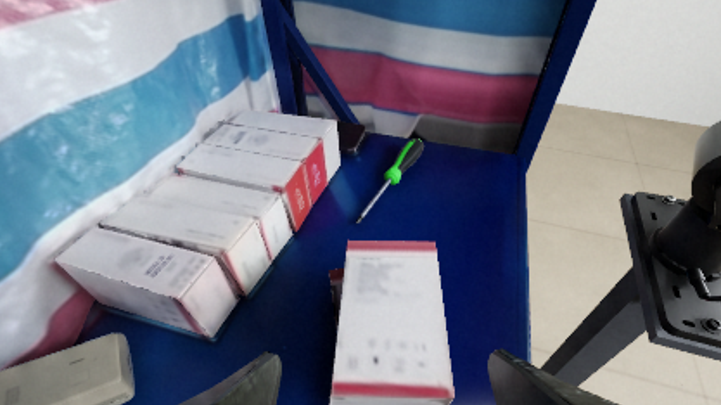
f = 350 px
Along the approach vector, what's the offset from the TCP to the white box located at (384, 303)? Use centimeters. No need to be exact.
To be level with the white box located at (384, 303), the gripper must still advance 8cm.
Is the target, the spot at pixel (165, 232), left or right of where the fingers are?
Measured against the claw, the spot at pixel (165, 232) lies left.
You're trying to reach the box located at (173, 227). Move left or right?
To reach the box located at (173, 227), the hand has to go left.
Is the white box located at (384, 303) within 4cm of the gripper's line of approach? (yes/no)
No.
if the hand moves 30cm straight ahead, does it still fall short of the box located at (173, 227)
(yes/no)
No.
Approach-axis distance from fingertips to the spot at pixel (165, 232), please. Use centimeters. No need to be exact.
Ignoring sideways offset, the spot at pixel (165, 232) is ahead of the fingertips along the gripper's axis by 17cm.
